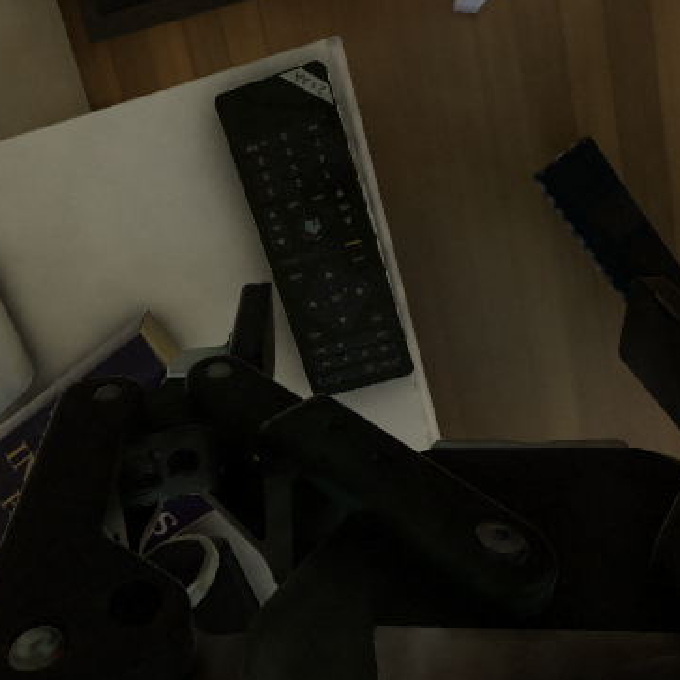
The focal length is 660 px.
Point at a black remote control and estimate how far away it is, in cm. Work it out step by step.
Position in the image: (332, 345)
Edges: (267, 76), (370, 385)
Apparent size = √((370 − 267)² + (385 − 76)²) = 326 px
Real size ≈ 15.8 cm
Depth = focal length × real size / apparent size = 660 × 15.8 / 326 = 32.0 cm
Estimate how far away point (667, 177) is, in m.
0.912
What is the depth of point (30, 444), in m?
0.364
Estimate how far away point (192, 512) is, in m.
0.366
